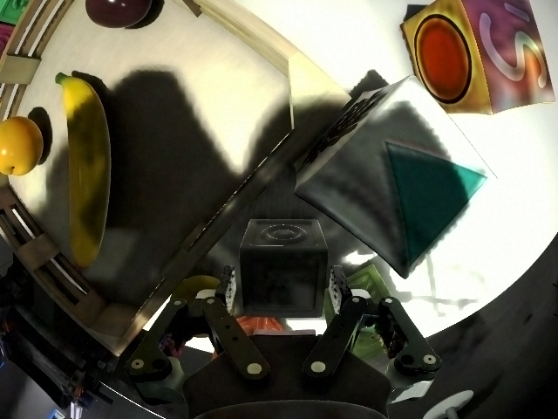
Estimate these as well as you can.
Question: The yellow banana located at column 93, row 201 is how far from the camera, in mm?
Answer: 163

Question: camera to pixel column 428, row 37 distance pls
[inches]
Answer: 4.9

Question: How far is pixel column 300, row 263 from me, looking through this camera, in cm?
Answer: 15.4

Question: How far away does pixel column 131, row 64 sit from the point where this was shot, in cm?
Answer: 16.0

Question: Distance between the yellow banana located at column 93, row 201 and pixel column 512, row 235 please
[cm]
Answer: 40.7

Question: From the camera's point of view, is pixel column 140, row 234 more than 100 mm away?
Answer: Yep

